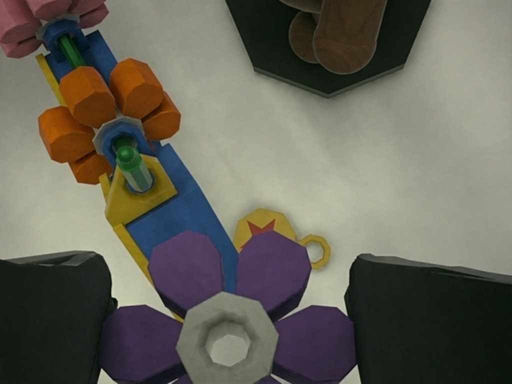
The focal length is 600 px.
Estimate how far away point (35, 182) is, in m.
0.386
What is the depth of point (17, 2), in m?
0.206
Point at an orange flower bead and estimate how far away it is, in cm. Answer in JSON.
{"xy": [80, 148], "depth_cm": 19.3}
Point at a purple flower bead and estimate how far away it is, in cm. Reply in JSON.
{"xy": [167, 355], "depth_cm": 10.3}
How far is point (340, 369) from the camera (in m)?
0.102
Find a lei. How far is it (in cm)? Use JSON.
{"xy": [135, 178], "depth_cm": 12.8}
